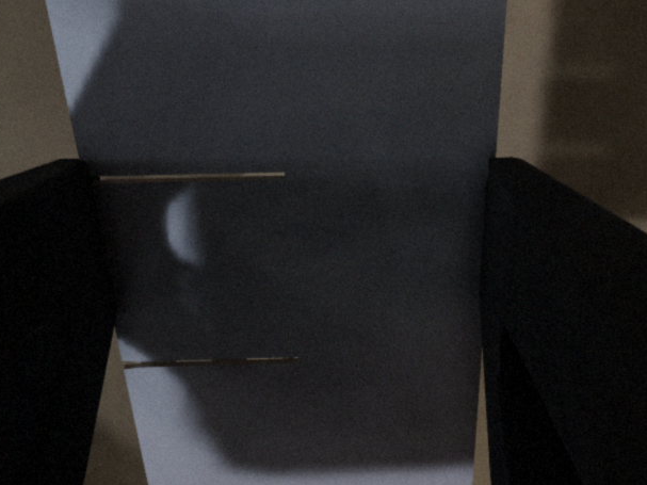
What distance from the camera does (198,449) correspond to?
0.096 meters

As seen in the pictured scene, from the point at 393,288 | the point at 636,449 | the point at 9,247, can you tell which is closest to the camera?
the point at 636,449

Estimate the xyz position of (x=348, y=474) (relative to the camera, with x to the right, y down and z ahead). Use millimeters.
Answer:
(3, 24, 98)

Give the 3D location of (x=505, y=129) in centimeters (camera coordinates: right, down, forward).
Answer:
(4.4, -2.7, 22.2)

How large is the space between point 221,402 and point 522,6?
142mm

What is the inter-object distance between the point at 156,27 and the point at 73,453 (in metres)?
0.033

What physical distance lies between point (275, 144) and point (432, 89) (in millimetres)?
13

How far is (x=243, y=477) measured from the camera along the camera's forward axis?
0.098 m

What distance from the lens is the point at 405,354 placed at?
0.088 m

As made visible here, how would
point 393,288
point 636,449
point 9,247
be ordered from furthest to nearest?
point 393,288 > point 9,247 > point 636,449

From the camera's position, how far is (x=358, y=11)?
2.65 inches

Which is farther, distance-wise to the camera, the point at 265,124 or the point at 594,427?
the point at 265,124

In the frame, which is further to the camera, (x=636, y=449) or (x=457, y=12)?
(x=457, y=12)

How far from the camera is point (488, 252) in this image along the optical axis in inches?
2.95

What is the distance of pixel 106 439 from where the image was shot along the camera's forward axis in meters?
0.295

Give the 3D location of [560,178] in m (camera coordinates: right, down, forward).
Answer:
(0.059, -0.016, 0.229)

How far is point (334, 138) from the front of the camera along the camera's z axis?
7.4 cm

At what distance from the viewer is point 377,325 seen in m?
0.086

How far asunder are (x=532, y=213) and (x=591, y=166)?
0.592 ft

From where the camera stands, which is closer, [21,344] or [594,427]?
[594,427]

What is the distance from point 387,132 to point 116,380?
0.728ft

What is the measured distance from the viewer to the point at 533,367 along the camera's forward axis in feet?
0.179
